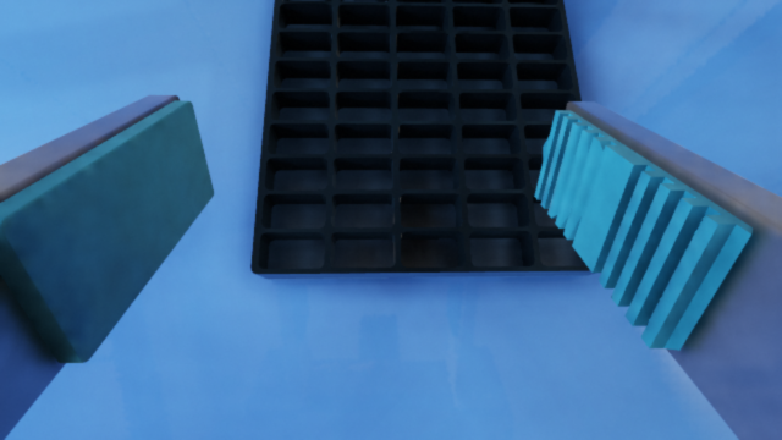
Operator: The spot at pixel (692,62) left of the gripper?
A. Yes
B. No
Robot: B
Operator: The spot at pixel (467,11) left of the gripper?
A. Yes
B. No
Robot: B
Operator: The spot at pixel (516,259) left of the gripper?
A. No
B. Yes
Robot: A
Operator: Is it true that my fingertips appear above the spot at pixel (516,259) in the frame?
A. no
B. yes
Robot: B
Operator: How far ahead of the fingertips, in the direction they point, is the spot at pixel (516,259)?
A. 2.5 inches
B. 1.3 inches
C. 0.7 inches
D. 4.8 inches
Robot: C
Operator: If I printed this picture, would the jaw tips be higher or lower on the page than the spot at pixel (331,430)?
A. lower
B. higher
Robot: B
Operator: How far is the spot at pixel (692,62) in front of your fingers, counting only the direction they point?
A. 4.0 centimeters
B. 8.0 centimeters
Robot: B
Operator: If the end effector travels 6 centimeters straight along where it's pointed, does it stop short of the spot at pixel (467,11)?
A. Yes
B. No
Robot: A
